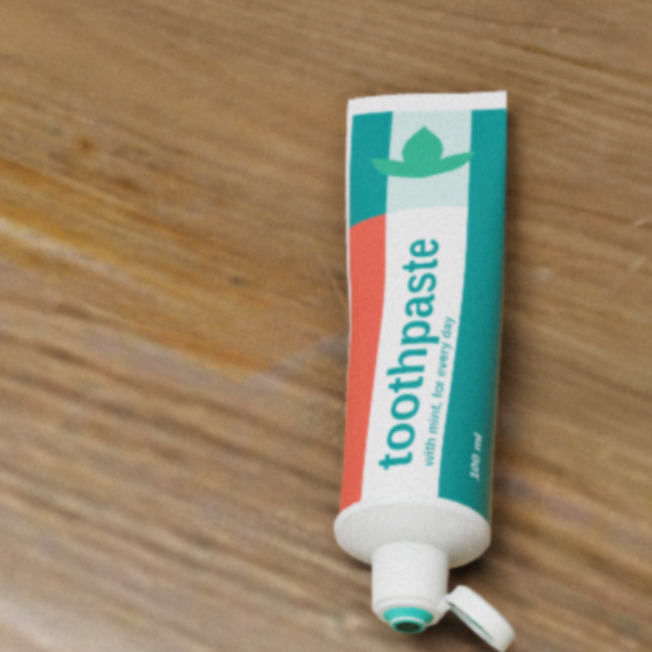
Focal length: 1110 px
How big is the depth gap between the point at x=586, y=89 and the point at x=206, y=522, in millimetres?
76 mm.

Check which of the point at x=144, y=88 and the point at x=227, y=612 is farther from the camera.
The point at x=144, y=88 is deeper.

I want to know how far the point at x=206, y=522 is from the point at x=634, y=174. I need it in millimetres.
Approximately 179 mm.

distance camera the point at x=578, y=491
I need it in millimetres.
The point at x=578, y=491 sits about 308 mm away.

Depth to the point at x=634, y=174, please. I need it in millimetres.
364 mm from the camera.

